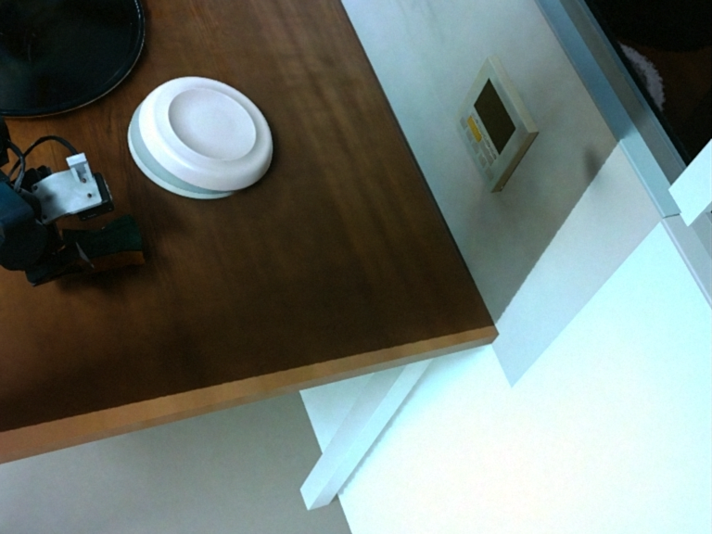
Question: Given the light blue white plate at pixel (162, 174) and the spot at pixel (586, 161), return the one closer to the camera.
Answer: The spot at pixel (586, 161)

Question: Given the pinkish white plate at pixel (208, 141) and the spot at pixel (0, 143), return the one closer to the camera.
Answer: The spot at pixel (0, 143)

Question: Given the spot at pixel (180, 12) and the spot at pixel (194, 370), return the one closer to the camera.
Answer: The spot at pixel (194, 370)

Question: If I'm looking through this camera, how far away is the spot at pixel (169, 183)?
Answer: Approximately 1.36 m

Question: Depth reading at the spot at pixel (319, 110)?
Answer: Approximately 1.52 m

